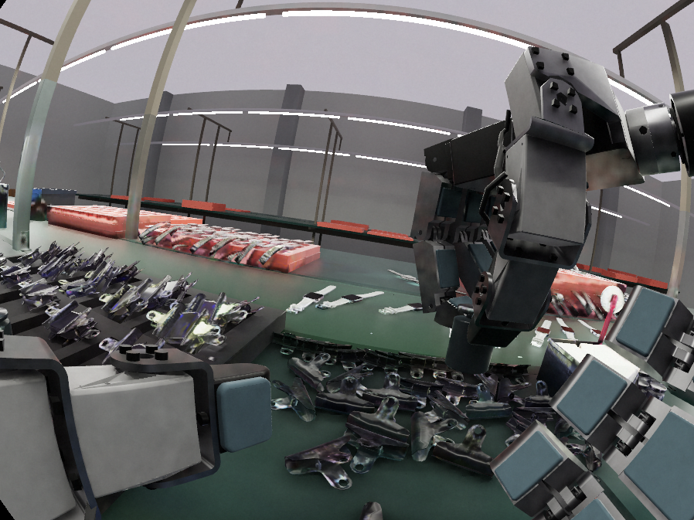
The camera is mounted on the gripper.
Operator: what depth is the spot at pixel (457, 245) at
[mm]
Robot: It's about 241 mm away.
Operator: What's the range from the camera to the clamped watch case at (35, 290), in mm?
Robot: I'd say 241 mm.
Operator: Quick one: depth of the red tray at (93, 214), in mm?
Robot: Roughly 849 mm from the viewpoint.
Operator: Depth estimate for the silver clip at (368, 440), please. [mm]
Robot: Around 199 mm.
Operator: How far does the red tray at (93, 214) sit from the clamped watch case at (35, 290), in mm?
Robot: 845 mm or so.
